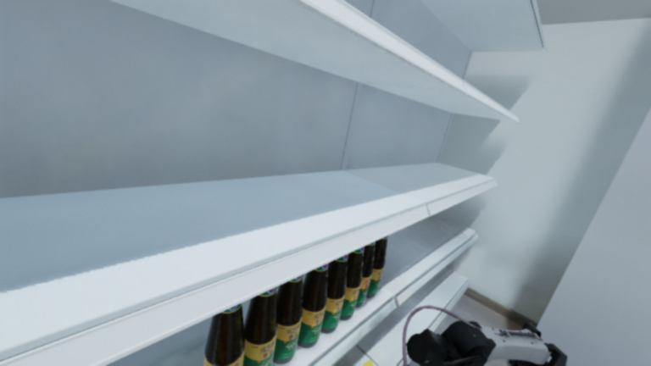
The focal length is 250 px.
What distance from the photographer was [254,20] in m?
0.34

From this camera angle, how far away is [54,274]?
245 mm

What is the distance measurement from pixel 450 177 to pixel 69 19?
120.6cm

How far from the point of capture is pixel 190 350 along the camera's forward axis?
51.5cm

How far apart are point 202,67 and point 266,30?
0.18 m

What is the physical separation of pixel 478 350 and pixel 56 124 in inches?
34.40

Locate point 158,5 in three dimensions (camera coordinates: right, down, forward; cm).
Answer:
(-23.0, -24.5, 34.8)

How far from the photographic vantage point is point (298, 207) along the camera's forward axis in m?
0.51

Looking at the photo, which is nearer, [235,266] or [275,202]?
[235,266]

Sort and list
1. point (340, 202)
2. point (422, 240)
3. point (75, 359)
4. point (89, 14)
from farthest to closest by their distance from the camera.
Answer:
point (422, 240) → point (340, 202) → point (89, 14) → point (75, 359)

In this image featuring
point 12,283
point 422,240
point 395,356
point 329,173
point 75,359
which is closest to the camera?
point 75,359

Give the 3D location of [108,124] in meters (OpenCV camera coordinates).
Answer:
(-0.355, -0.096, 0.412)

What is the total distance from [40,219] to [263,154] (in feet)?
1.30

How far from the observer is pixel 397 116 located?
3.389ft

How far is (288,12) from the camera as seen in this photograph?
0.926ft

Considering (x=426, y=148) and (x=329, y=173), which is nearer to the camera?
(x=329, y=173)

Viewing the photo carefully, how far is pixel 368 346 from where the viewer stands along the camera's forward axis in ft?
3.04

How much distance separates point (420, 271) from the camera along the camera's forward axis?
93.9 centimetres

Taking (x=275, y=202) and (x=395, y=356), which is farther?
(x=395, y=356)

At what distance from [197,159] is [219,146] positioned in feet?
0.17

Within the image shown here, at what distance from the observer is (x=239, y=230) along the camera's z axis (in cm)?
38.4

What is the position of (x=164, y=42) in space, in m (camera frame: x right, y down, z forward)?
(-0.274, -0.239, 0.430)

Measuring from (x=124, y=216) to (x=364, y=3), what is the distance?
769 millimetres
